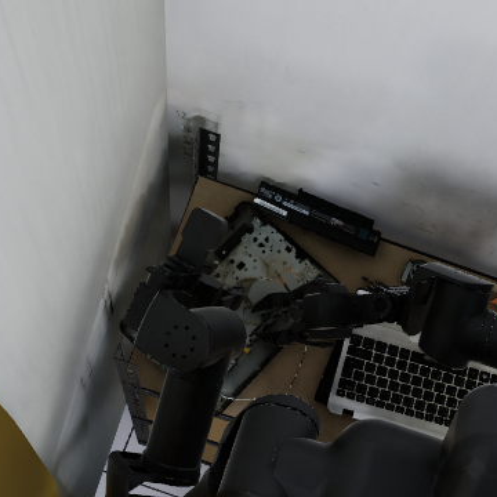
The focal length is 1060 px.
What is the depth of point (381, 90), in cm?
133.6
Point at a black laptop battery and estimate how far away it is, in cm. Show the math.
Location: (326, 224)
Edge pixels: (258, 190), (379, 240)
Apparent span = √((379 − 258)² + (240 − 190)²) = 131 px
Physical span ≈ 20.8 cm
Depth = focal length × physical span / apparent span = 1060 × 20.8 / 131 = 168.3 cm
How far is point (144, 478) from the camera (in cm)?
136.3
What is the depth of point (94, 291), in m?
1.44
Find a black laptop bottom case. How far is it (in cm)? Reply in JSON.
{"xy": [240, 218], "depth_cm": 167.8}
